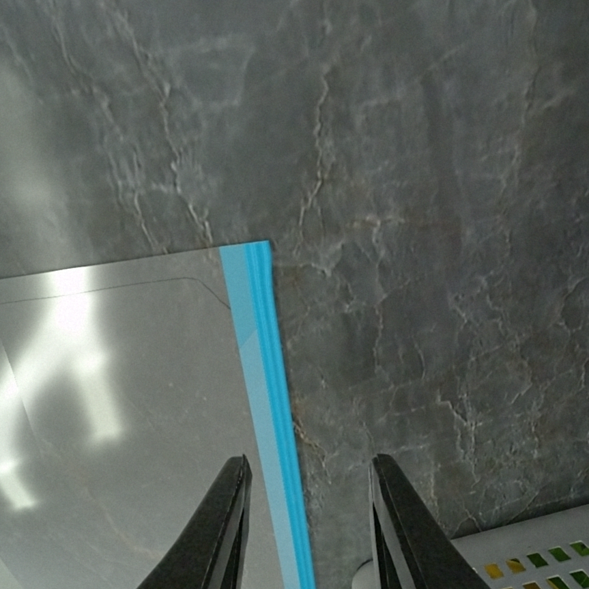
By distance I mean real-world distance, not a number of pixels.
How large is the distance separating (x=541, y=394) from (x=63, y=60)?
8.79 inches

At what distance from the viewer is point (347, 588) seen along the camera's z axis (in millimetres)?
191

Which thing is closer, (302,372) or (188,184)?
(188,184)

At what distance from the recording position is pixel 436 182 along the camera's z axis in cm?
13.0

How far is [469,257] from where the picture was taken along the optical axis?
138 mm

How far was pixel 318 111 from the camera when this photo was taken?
4.77 inches

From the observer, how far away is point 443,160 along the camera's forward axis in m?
0.13

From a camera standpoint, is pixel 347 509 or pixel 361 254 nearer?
pixel 361 254

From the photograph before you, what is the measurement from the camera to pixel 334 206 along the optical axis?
13.0 cm

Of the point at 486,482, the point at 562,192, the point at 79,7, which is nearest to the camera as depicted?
the point at 79,7

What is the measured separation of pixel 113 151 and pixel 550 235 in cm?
16.2

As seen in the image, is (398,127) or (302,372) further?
(302,372)

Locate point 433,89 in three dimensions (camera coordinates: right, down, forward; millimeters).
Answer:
(46, -67, 121)

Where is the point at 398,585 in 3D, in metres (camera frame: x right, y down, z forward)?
(0.023, 0.065, 0.074)

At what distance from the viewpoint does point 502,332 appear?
0.15 meters

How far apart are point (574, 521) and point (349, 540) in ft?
0.37

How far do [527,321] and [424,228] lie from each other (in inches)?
2.45

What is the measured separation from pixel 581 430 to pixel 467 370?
0.07 m

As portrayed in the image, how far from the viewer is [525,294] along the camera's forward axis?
144mm

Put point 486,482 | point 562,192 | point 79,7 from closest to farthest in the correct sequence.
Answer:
point 79,7 → point 562,192 → point 486,482

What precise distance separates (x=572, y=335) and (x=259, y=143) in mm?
151

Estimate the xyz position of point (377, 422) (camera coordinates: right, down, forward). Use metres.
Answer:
(0.038, 0.060, 0.159)

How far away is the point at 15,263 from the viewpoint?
0.425 feet
